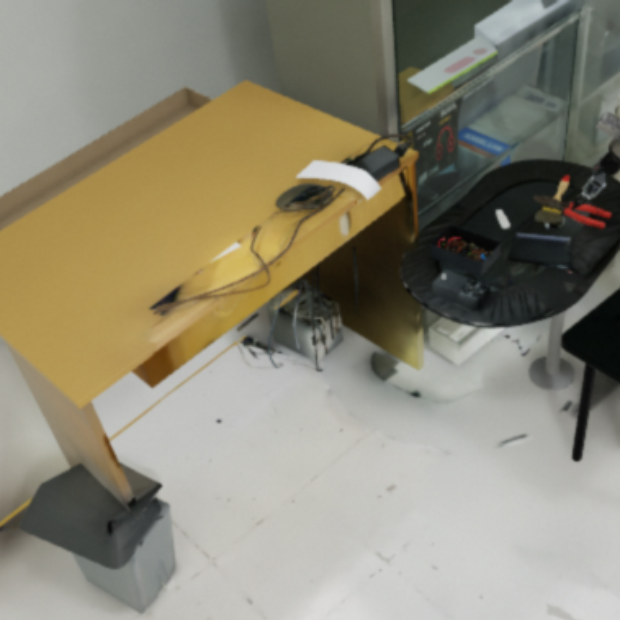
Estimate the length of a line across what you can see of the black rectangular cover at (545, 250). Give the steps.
Actual size ~ 14.3 cm
Endpoints: (510, 247), (570, 253)
Size in the image = sqrt((570 - 510)**2 + (253 - 247)**2) = 60 px
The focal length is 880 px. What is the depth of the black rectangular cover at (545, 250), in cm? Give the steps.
Depth = focal length * actual size / size in the image = 880 * 14.3 / 60 = 209.7 cm
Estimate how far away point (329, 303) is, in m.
2.62
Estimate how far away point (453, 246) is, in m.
2.23
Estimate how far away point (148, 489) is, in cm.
200.8
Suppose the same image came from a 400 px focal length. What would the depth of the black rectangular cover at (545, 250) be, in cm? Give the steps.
Depth = focal length * actual size / size in the image = 400 * 14.3 / 60 = 95.3 cm
